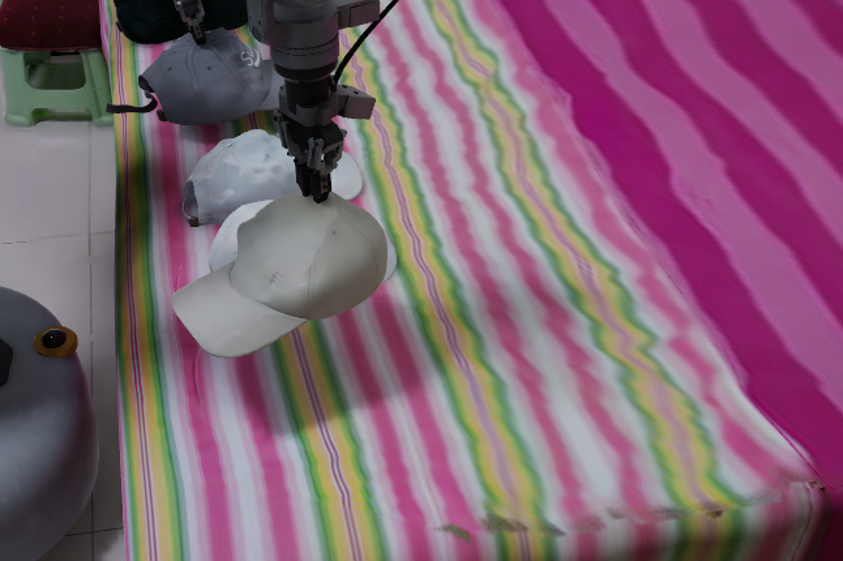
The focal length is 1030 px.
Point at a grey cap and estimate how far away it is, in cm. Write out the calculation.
Pixel: (192, 98)
Edges: (185, 35), (200, 124)
Span in pixels = √((200 - 185)² + (124 - 35)²) = 90 px
Real span ≈ 15.2 cm
Depth = focal length · real span / span in pixels = 1030 · 15.2 / 90 = 174.0 cm
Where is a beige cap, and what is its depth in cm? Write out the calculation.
Pixel: (320, 264)
Edges: (180, 320), (376, 221)
Span in pixels = √((376 - 180)² + (320 - 221)²) = 220 px
Real span ≈ 25.8 cm
Depth = focal length · real span / span in pixels = 1030 · 25.8 / 220 = 120.8 cm
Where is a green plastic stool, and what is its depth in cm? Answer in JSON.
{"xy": [11, 63], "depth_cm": 253.6}
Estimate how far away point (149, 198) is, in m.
1.64
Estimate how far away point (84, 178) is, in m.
2.49
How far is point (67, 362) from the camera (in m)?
1.67
